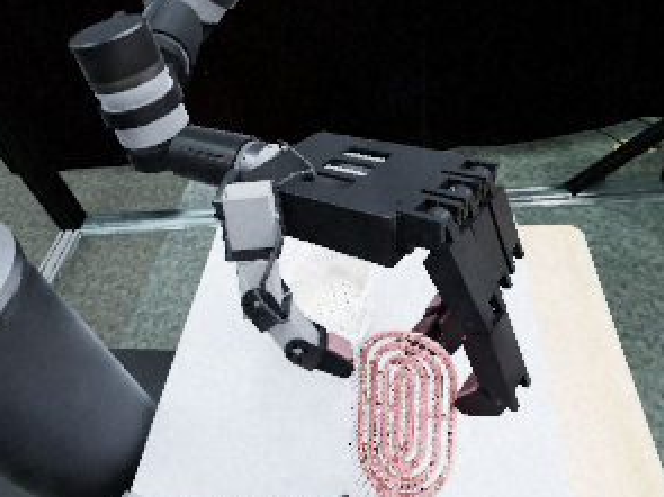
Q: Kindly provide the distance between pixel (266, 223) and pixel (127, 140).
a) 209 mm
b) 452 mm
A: a
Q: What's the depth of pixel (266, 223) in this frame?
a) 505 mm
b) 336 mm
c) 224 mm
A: b
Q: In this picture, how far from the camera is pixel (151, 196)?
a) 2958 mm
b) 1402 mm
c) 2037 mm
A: c
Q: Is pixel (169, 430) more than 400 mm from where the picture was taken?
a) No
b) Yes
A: b
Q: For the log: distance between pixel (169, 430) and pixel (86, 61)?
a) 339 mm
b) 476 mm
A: b
